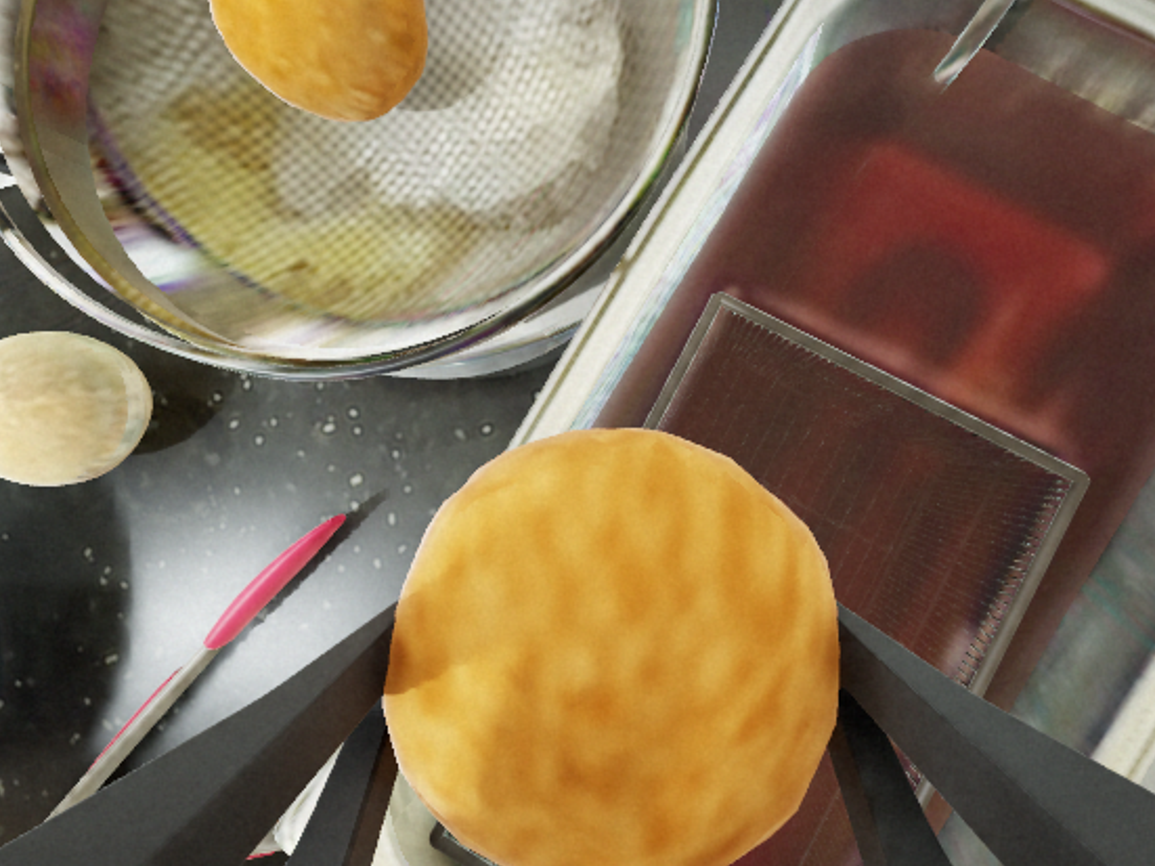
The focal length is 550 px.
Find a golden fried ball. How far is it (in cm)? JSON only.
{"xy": [625, 661], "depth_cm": 7.0}
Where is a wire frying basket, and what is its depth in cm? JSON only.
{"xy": [774, 326], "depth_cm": 16.5}
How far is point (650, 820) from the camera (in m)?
0.069
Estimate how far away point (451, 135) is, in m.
0.250
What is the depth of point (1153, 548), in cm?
15.2
